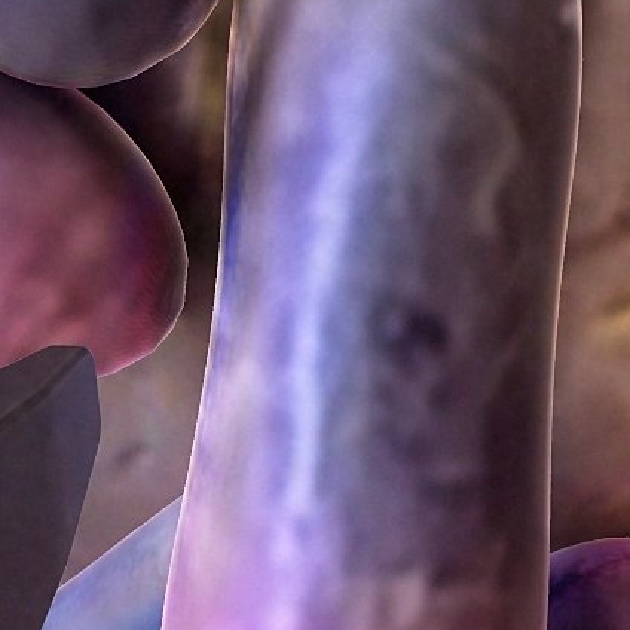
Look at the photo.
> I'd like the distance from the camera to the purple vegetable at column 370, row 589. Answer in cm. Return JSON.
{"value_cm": 17.6}
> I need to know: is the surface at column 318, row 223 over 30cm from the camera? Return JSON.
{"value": false}
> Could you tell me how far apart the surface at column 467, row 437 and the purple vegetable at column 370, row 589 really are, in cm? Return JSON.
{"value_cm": 2.8}
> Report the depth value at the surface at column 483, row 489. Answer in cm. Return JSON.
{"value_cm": 17.9}
